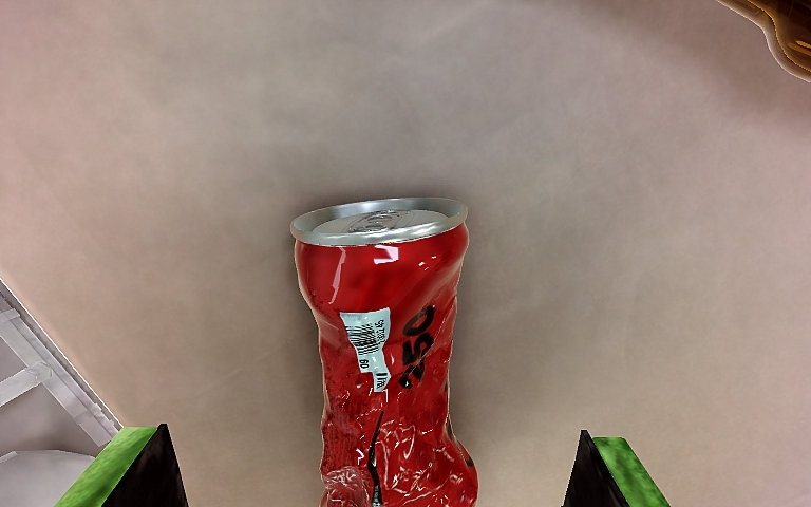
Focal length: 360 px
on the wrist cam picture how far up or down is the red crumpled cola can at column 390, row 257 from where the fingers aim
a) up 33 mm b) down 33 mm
a) up 33 mm
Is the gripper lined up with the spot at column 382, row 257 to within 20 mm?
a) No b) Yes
a) No
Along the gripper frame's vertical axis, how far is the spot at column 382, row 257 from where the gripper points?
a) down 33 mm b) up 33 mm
b) up 33 mm
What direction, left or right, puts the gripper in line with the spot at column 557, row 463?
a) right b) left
a) right
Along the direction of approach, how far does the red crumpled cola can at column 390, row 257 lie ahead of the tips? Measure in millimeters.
20 mm
